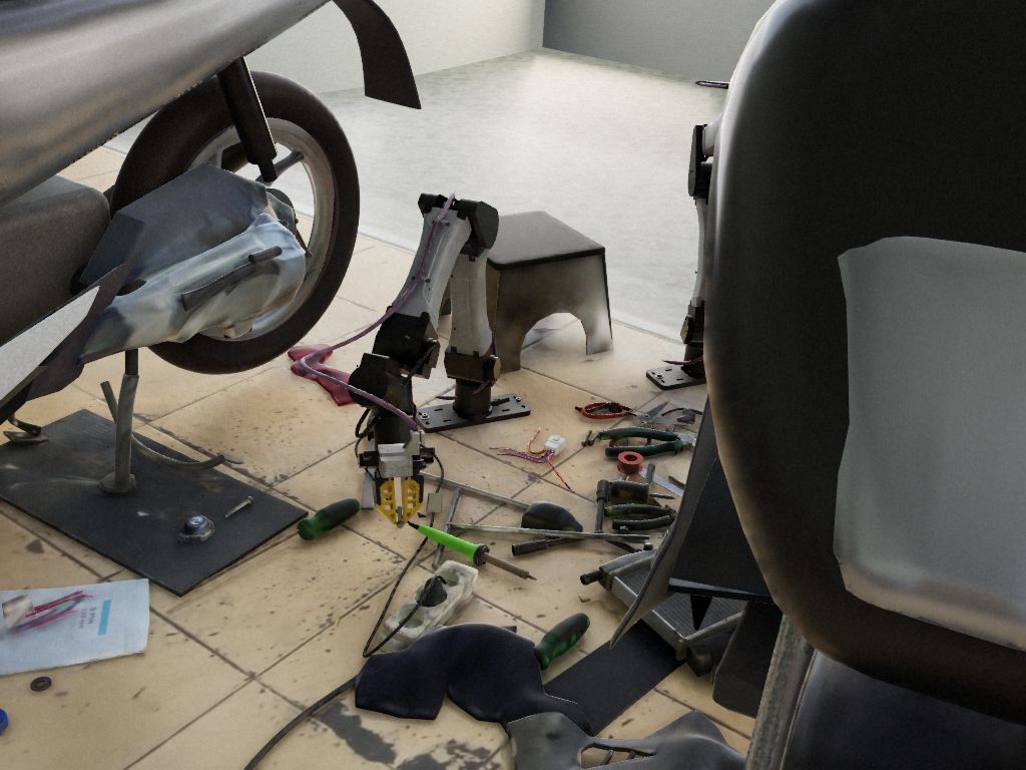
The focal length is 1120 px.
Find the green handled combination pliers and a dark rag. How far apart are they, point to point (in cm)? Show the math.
Green handled combination pliers: at (670, 438), depth ≈ 188.5 cm
Dark rag: at (489, 656), depth ≈ 135.4 cm
Offset in the image plane ≈ 37.8 cm
Depth offset = 188.5 - 135.4 = 53.1 cm
Total distance = sqrt(offset in the image plane^2 + depth offset^2) = sqrt(37.8^2 + 53.1^2) = 65.2 cm
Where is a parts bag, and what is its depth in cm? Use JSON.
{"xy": [40, 632], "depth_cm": 139.3}
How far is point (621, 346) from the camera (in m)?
2.229
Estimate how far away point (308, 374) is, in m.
2.035
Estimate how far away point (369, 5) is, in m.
1.864
